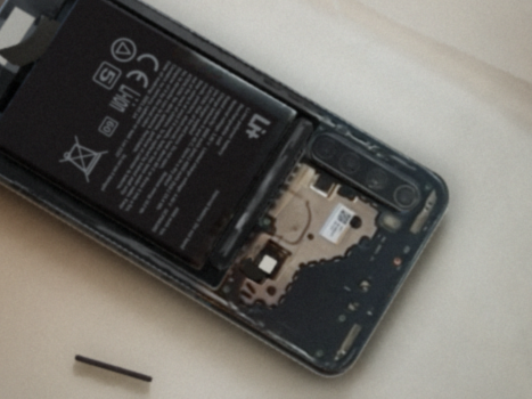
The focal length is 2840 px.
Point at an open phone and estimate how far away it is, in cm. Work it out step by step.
Pixel: (134, 161)
Edges: (103, 213), (198, 53)
Span in the image = sqrt((198 - 103)**2 + (213 - 53)**2) = 186 px
Actual span ~ 6.1 cm
Depth = focal length * actual span / span in the image = 2840 * 6.1 / 186 = 93.1 cm
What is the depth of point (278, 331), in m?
0.890
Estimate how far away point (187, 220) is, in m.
0.898
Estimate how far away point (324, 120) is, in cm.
90.8
